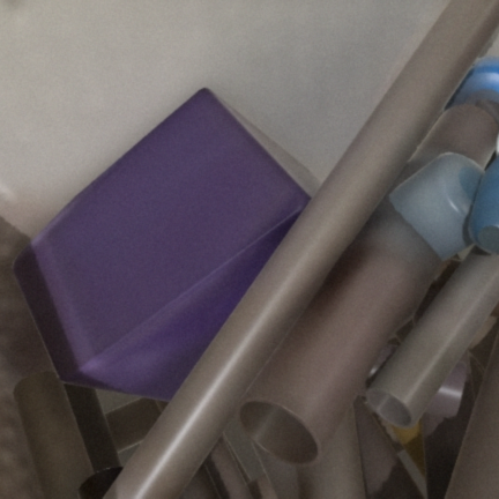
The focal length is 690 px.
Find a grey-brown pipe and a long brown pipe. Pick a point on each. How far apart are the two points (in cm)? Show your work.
Grey-brown pipe: at (444, 350), depth ≈ 22.0 cm
Long brown pipe: at (354, 186), depth ≈ 23.2 cm
Difference in the image plane ≈ 6.0 cm
Depth difference = 23.2 - 22.0 = 1.2 cm
Straight-line distance = √(difference in the image plane² + depth difference²) = √(6.0² + 1.2²) = 6.1 cm
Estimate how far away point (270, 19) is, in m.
0.275
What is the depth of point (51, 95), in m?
0.254
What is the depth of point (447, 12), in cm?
24.6
